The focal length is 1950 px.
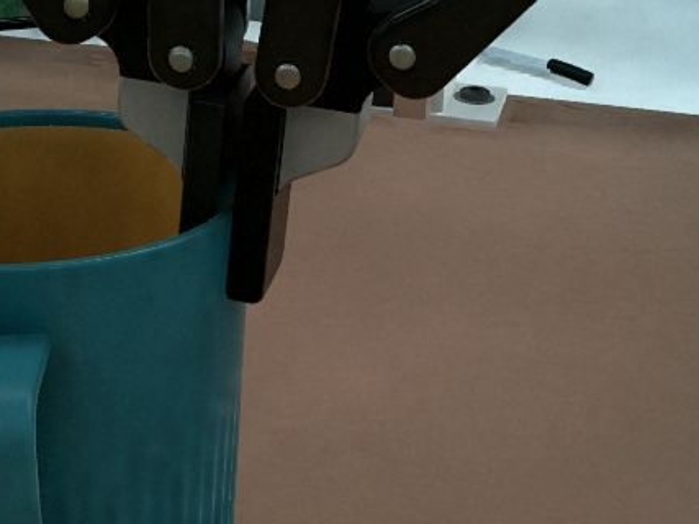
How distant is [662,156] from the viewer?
2.296 feet

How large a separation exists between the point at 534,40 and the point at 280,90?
0.537 metres

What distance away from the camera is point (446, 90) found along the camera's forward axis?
2.376 ft

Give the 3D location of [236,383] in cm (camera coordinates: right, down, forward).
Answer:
(-2.1, 2.2, 35.4)

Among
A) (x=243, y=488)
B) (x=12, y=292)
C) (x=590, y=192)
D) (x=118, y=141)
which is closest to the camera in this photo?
(x=12, y=292)

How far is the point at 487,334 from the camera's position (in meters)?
0.557

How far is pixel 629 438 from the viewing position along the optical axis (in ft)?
1.657

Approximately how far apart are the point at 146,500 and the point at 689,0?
0.628 meters

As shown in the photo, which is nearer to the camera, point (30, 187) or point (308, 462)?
point (30, 187)

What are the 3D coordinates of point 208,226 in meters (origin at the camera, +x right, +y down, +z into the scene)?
(-0.024, -0.006, 0.327)

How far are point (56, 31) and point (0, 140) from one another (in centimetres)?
6.6

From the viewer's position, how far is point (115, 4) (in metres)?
0.319

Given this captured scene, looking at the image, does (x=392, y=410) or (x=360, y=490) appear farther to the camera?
(x=392, y=410)

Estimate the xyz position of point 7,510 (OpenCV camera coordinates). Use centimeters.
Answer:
(-5.2, 3.8, 29.8)

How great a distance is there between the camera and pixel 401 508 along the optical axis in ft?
1.532

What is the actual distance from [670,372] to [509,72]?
0.919 ft

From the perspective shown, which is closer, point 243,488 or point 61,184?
point 61,184

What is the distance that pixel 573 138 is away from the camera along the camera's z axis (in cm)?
71.2

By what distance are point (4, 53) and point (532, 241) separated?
25.6 centimetres

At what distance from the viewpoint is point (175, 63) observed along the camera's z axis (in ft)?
1.043

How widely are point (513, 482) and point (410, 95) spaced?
0.187m

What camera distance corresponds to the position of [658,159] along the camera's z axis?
0.696 meters

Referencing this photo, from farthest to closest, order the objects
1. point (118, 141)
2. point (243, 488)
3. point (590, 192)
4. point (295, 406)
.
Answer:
point (590, 192) → point (295, 406) → point (243, 488) → point (118, 141)
